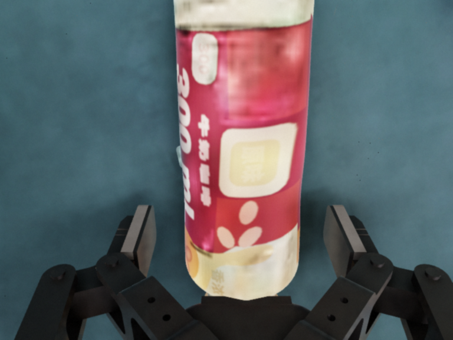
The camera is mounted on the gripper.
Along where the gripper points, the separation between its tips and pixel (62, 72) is 2.9 cm.
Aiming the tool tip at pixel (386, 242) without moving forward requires 8.6 cm right and 2.8 cm down.
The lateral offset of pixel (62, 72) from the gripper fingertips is 8.9 cm left.
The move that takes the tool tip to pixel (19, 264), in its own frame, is 13.0 cm left, 4.3 cm down and 1.0 cm forward.
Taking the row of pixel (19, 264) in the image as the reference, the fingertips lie above it.
